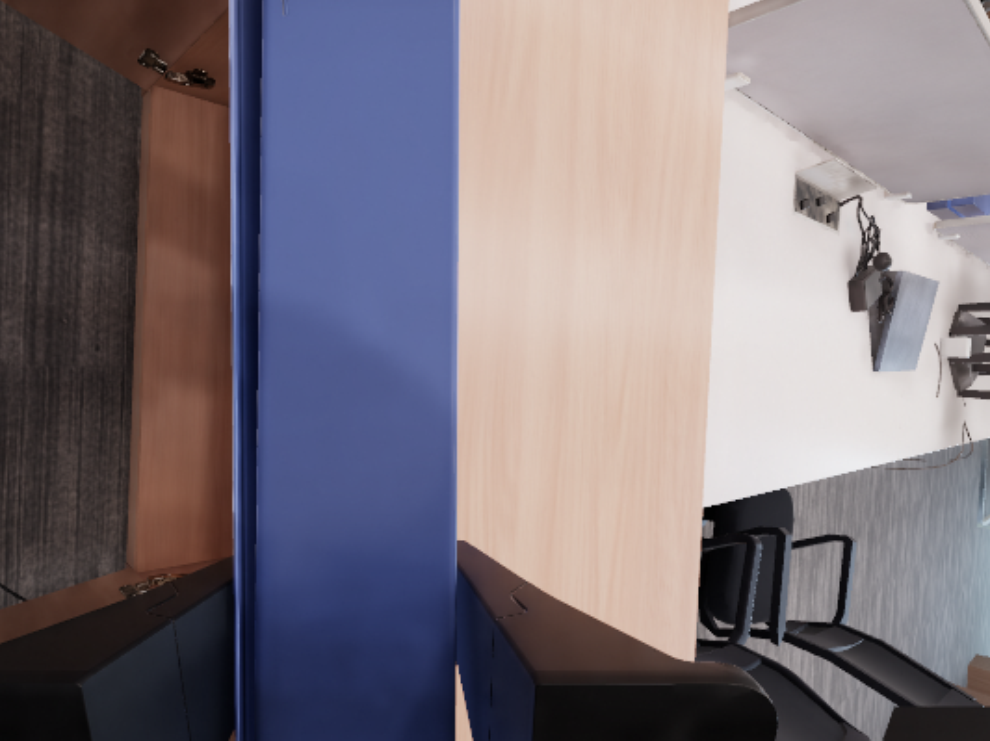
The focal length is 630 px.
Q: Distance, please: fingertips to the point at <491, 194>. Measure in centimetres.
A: 38.9
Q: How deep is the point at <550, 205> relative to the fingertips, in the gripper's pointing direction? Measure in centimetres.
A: 42.1
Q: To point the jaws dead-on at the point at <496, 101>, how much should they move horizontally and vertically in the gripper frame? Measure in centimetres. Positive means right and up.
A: (+6.7, +14.0)
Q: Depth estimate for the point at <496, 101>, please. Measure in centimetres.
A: 48.6
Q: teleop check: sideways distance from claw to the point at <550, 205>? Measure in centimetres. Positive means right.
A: +11.8
